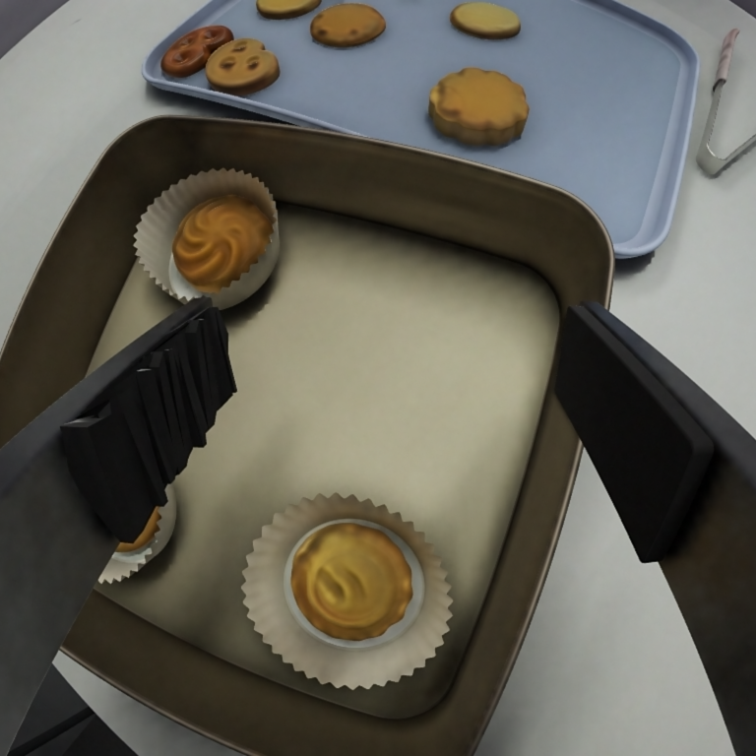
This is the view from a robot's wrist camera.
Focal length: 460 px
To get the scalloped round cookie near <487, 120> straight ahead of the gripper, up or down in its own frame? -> In gripper coordinates, pointing straight at the scalloped round cookie near <487, 120> requires the gripper to move up.
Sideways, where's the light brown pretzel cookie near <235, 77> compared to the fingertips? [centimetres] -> Approximately 8.6 cm left.
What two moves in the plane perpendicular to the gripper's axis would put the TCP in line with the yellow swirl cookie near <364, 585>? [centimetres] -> To line the gripper up with the yellow swirl cookie near <364, 585> in its own frame, it should move 0.8 cm left and 8.4 cm down.
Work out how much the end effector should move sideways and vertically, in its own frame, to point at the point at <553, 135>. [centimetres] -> The in-plane displacement from the gripper axis to the point at <553, 135> amounts to 7.3 cm right and 5.3 cm up.
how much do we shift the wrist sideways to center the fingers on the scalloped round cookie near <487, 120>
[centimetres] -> Around 3.8 cm right.
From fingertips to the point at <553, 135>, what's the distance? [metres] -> Distance is 0.168 m.
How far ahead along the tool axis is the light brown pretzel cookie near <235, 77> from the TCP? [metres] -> The light brown pretzel cookie near <235, 77> is 0.160 m ahead.
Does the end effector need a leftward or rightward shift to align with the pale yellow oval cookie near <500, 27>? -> I'm going with right.
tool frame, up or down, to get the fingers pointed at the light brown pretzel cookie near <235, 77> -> In the gripper frame, the vertical direction toward the light brown pretzel cookie near <235, 77> is up.
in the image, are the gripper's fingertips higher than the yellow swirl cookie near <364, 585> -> Yes.
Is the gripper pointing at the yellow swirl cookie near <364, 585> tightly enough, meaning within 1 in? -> No.
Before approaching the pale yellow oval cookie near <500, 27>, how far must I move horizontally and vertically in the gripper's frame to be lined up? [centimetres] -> To center the pale yellow oval cookie near <500, 27> on the tool axis, the gripper moves 5.6 cm right and 12.1 cm up.
